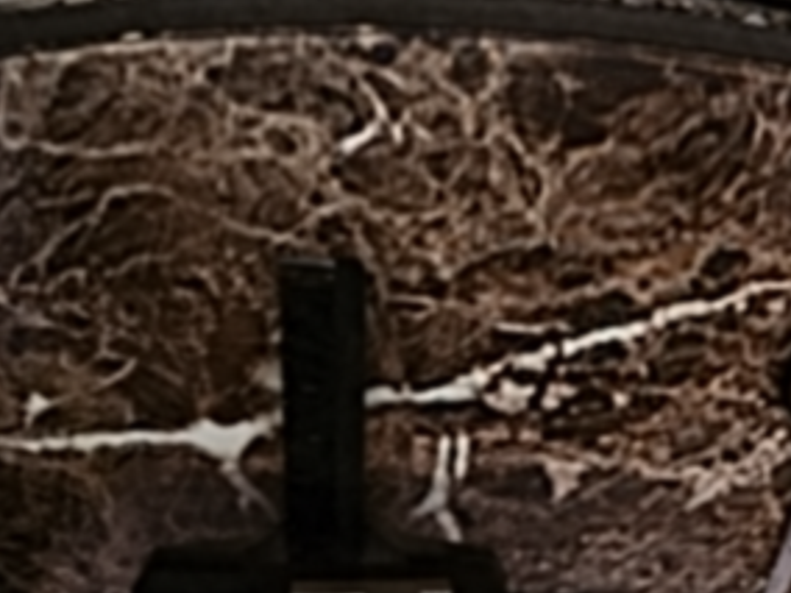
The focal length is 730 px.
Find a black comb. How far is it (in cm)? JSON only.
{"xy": [316, 313], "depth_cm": 17.9}
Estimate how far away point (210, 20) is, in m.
0.163
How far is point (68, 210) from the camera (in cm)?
18.4
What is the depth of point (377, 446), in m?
0.212
